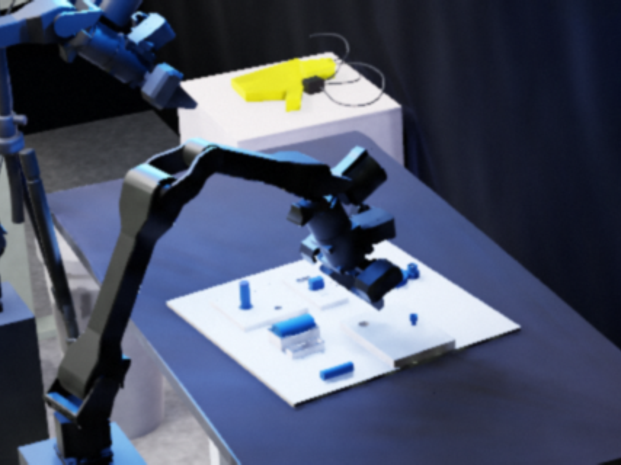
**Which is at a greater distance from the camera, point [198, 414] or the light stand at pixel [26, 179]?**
That would be the light stand at pixel [26, 179].

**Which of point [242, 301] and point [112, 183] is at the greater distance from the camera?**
point [112, 183]

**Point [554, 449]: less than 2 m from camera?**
No.

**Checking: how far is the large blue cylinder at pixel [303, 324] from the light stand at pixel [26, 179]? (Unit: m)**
Somewhere around 0.66 m.

